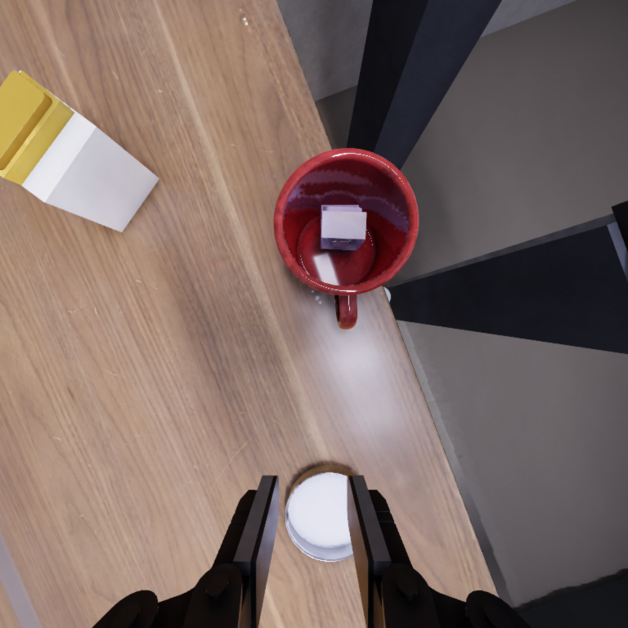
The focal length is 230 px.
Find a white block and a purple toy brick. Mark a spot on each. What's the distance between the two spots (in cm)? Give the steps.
White block: at (101, 172), depth ≈ 18.1 cm
Purple toy brick: at (347, 234), depth ≈ 16.4 cm
Offset in the image plane ≈ 19.9 cm
Depth offset = 18.1 − 16.4 = 1.7 cm
Total distance = √(offset in the image plane² + depth offset²) = √(19.9² + 1.7²) = 20.0 cm
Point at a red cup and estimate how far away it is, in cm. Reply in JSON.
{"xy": [334, 271], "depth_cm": 22.0}
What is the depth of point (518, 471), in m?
1.10
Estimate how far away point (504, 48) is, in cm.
105.4
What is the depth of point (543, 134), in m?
1.06
